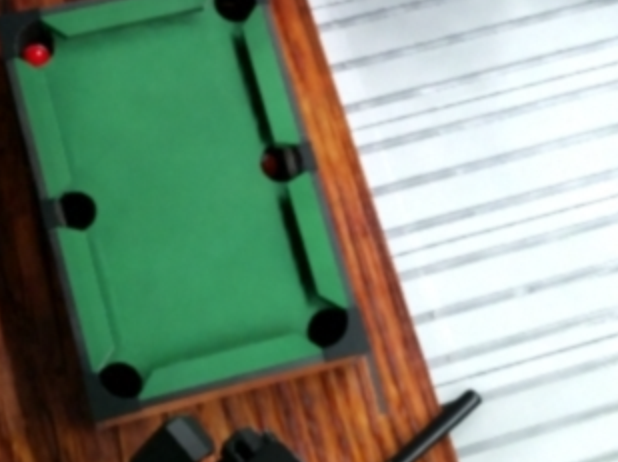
Operator: Estimate how far from the lens the green mini pool table at pixel (193, 253) is. (Unit: cm) Roughly is fine. Tell me briefly.
Robot: The depth is 109 cm.
Operator: Can you tell how far the spot at pixel (147, 305) is from the camera? (Unit: cm) Roughly is fine. Tell me briefly.
Robot: Around 108 cm.
Operator: Range to the spot at pixel (71, 449)? (Unit: cm) Roughly is fine. Tell me briefly.
Robot: It's 109 cm away.
Operator: Next, the distance between the spot at pixel (367, 273) and the green mini pool table at pixel (193, 253). (Unit: cm) Roughly is fine. Tell me briefly.
Robot: Around 16 cm, point to point.
Operator: What is the depth value of the spot at pixel (107, 79)? (Unit: cm) Roughly is fine. Tell me briefly.
Robot: I'd estimate 112 cm.
Operator: I'd like the distance from the camera to the spot at pixel (367, 273). (Unit: cm) Roughly is fine. Tell me briefly.
Robot: Roughly 116 cm.
Operator: I want to know how far the spot at pixel (429, 269) is from the camera. (Unit: cm) Roughly is fine. Tell me briefly.
Robot: Roughly 119 cm from the viewpoint.
